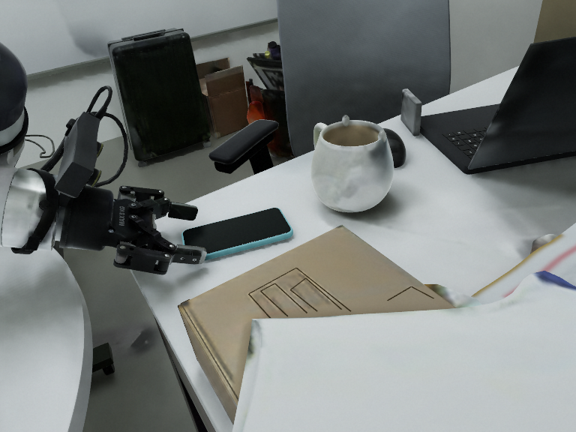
Which one is deeper in the image, pixel (x=390, y=100) or the cream mug located at (x=340, y=162)? Answer in a sentence. Answer: Pixel (x=390, y=100) is deeper.
Estimate the distance between the camera and the smartphone located at (x=217, y=244). Round it. Answer in a sentence. Answer: I'd say 55 cm.
Check whether the distance from the camera to the grey rectangular slab located at (x=410, y=110) is below 59 cm. True or false? Answer: false
In this photo, does the suitcase located at (x=159, y=97) lie less than 110 cm from the point the shot was taken from? True or false? Answer: false
When you look at this picture and think about how far things are from the camera, which would you say is nearer, pixel (x=276, y=282) or pixel (x=143, y=406)? Answer in a sentence. Answer: Pixel (x=276, y=282) is in front.
Work out whether pixel (x=59, y=266) or pixel (x=530, y=39) is the more distant one. Tell me briefly. Answer: Probably pixel (x=530, y=39).
